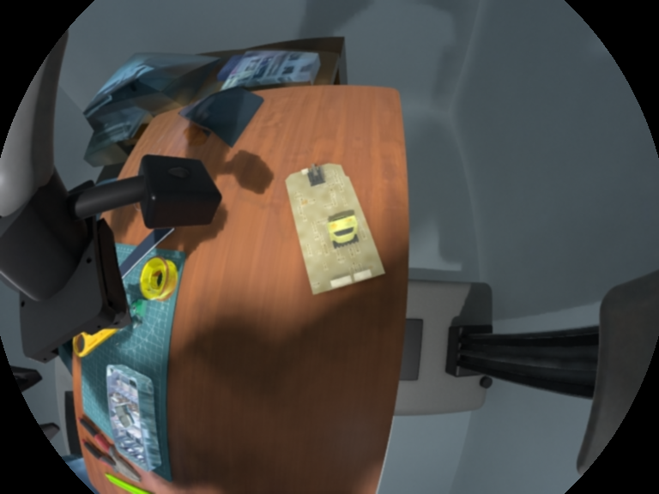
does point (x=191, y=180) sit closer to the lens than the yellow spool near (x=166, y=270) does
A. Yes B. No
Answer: A
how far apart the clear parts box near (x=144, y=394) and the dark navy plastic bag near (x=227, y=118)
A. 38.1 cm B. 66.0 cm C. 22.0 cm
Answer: A
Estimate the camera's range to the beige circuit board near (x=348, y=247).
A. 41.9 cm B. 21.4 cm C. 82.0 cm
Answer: B
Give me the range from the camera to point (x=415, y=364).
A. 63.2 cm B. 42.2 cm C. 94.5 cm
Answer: A
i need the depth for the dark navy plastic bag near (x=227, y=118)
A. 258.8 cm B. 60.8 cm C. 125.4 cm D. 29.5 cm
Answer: D
